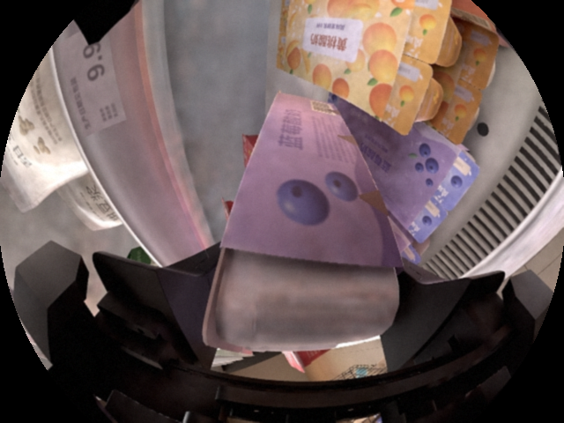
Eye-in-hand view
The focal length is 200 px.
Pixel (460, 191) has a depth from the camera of 14.0 cm.
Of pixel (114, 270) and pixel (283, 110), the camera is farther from pixel (283, 110).
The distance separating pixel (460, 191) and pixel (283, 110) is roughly 19.0 cm.
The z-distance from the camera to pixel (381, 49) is 10.5 cm.
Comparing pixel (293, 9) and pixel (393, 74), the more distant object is pixel (293, 9).
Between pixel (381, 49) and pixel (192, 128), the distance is 63.6 cm.
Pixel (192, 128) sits 58.4 cm from the camera.
